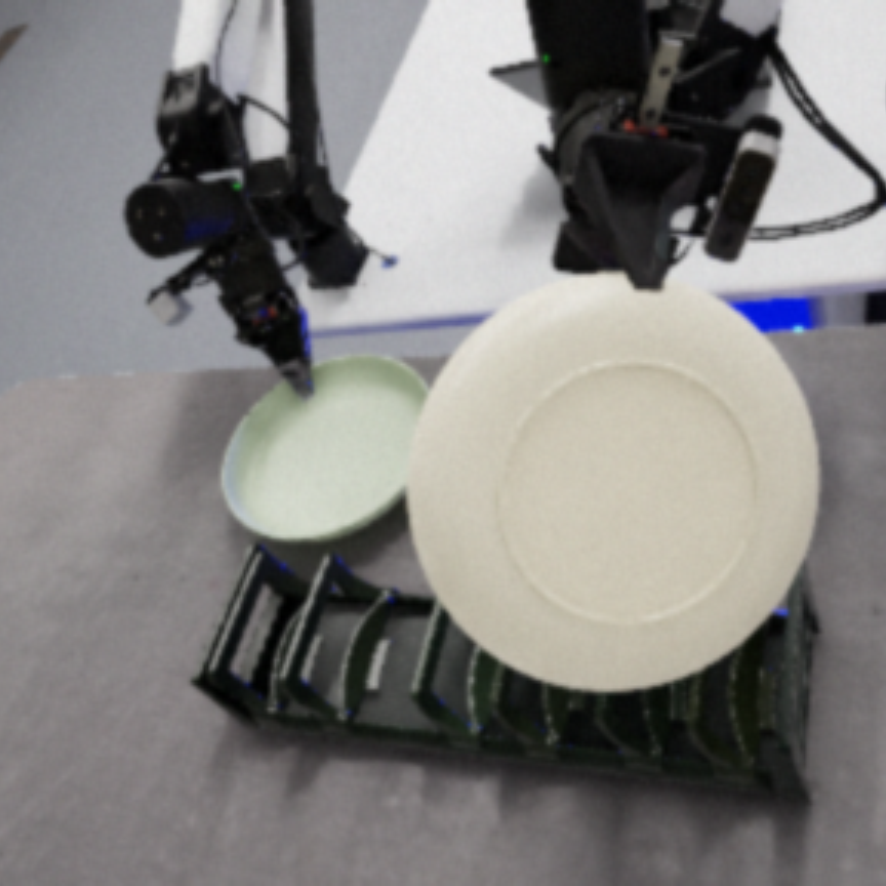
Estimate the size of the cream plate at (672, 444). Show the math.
Actual size ≈ 19.1 cm
Edges: (612, 270), (612, 692)
Size in the image = 692 − 270 = 422 px
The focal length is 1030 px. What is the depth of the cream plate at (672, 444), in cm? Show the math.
Distance = focal length × actual size / size in the image = 1030 × 19.1 / 422 = 46.6 cm
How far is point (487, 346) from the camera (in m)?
0.452
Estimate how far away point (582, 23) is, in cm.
52.5
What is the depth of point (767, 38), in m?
0.588
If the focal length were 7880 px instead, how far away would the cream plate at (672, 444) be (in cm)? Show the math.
Distance = focal length × actual size / size in the image = 7880 × 19.1 / 422 = 356.7 cm
